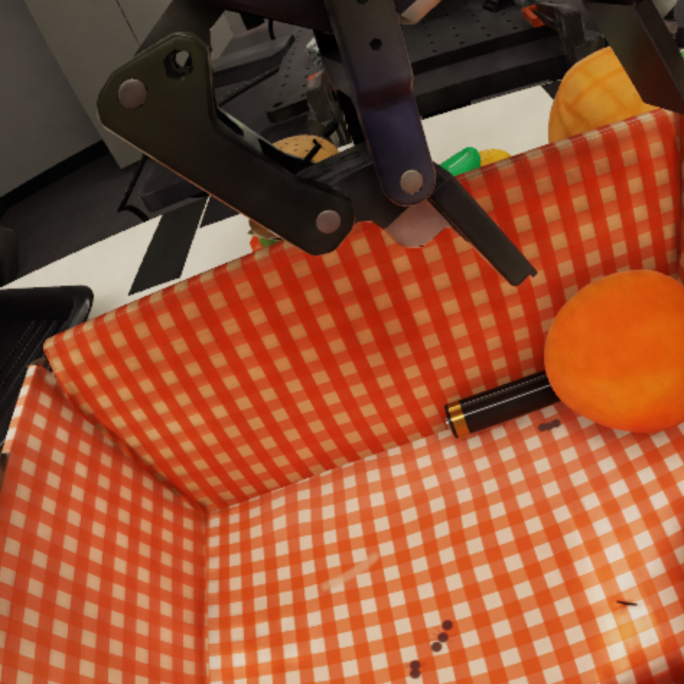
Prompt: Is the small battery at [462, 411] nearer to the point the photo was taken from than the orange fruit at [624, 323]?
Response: No.

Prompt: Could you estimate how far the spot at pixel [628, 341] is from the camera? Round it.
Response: 16 centimetres.

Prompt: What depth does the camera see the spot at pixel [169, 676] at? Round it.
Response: 18 centimetres.

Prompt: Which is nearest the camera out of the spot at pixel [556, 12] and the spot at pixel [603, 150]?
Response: The spot at pixel [603, 150].

